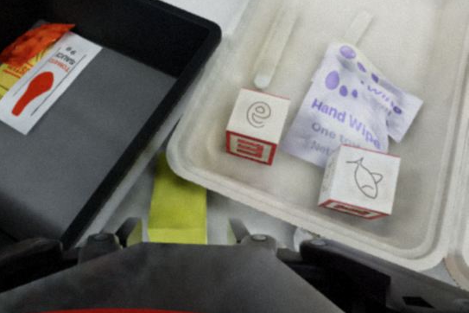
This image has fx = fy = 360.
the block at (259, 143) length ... 41 mm
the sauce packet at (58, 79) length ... 84 mm
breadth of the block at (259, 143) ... 29 mm
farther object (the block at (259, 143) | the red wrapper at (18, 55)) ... the red wrapper
